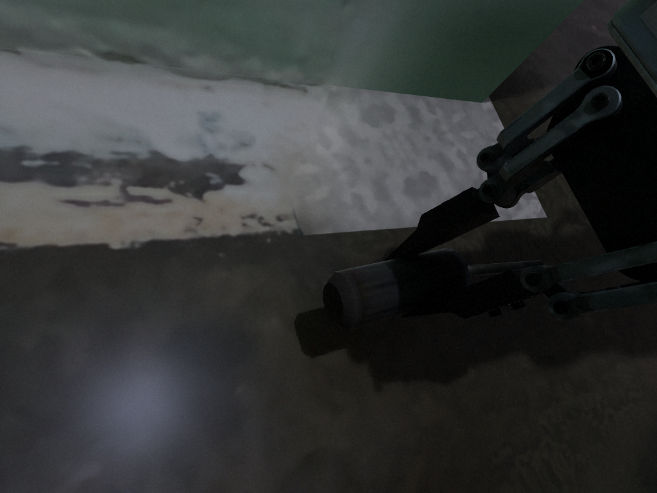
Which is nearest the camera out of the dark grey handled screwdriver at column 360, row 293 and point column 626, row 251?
point column 626, row 251
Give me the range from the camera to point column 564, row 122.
about 13.4cm
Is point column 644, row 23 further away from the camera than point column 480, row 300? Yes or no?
no
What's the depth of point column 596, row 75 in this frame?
about 13.5cm
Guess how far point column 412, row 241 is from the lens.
about 18.4cm
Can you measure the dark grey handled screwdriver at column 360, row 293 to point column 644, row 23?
about 12.1cm
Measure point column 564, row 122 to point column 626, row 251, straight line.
about 4.8cm
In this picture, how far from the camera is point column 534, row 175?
about 16.2cm
